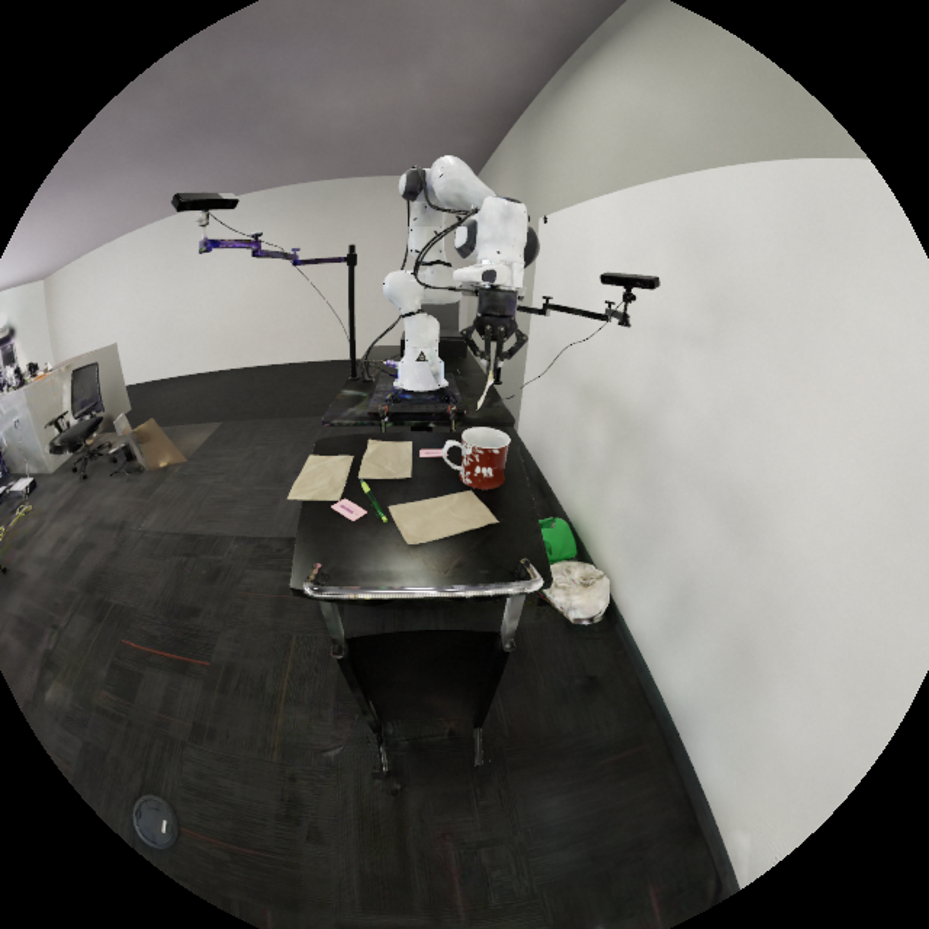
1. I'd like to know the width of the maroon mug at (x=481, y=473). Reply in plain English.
The breadth of the maroon mug at (x=481, y=473) is about 0.119 m.
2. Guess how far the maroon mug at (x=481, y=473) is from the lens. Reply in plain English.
From the lens, the maroon mug at (x=481, y=473) is about 0.663 m away.
